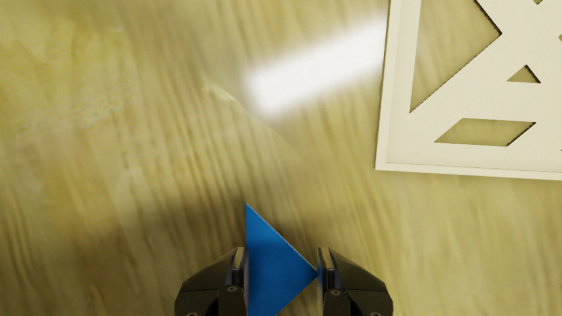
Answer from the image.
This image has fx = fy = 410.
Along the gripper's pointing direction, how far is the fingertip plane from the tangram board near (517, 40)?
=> 32 mm along the approach axis.
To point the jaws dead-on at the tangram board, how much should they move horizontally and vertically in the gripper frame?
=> Go 106 mm right and 99 mm up.
